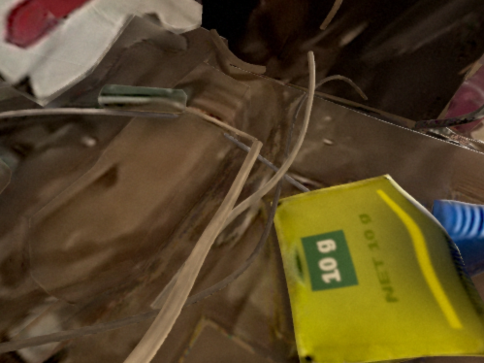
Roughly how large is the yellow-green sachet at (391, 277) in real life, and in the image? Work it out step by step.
Real size: about 5.9 cm
Edges: (373, 177), (406, 357)
Apparent size = sqrt((406 - 373)^2 + (357 - 177)^2) = 183 px
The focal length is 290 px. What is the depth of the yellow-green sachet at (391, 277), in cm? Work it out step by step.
Distance = focal length * real size / apparent size = 290 * 5.9 / 183 = 9.3 cm
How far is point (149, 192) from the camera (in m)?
0.113
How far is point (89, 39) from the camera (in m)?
0.112
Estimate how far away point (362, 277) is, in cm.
9.0
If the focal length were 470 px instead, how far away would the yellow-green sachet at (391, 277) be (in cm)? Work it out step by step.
Distance = focal length * real size / apparent size = 470 * 5.9 / 183 = 15.2 cm
